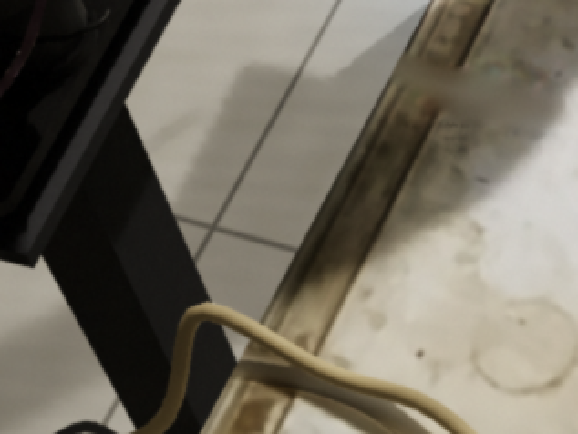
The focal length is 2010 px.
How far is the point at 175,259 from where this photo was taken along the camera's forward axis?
1.24 metres

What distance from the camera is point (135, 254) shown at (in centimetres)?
118.7

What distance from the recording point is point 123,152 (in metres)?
1.14

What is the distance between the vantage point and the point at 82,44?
1.04m

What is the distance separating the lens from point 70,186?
41.19 inches

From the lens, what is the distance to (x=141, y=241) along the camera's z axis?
1.19 meters

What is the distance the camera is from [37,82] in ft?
3.39

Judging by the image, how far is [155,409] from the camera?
1331 mm
